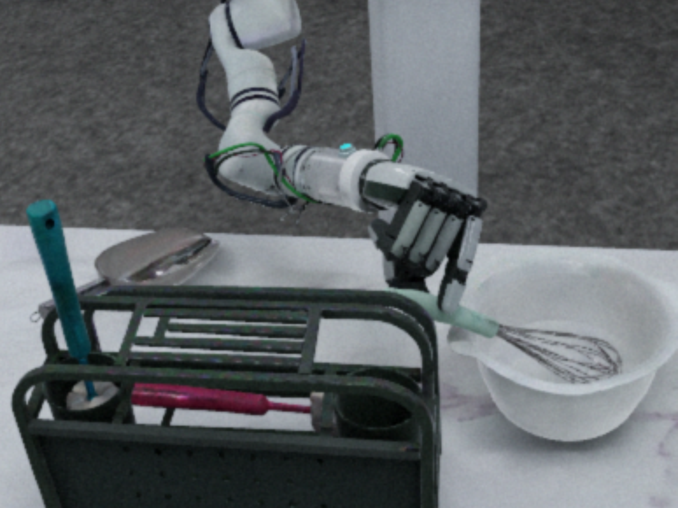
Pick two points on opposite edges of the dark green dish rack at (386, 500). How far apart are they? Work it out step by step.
Physical span ≈ 34.8 cm
Opposite edges: (17, 428), (441, 446)
Span in pixels = sqrt((441 - 17)^2 + (446 - 428)^2) = 424 px
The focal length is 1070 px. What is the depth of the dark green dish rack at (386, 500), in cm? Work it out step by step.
Distance = focal length * physical span / span in pixels = 1070 * 34.8 / 424 = 87.8 cm
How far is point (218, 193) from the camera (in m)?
2.799
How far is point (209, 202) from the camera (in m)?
2.772
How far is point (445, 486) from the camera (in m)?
1.047
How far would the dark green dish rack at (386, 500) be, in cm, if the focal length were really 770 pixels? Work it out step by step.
Distance = focal length * physical span / span in pixels = 770 * 34.8 / 424 = 63.2 cm
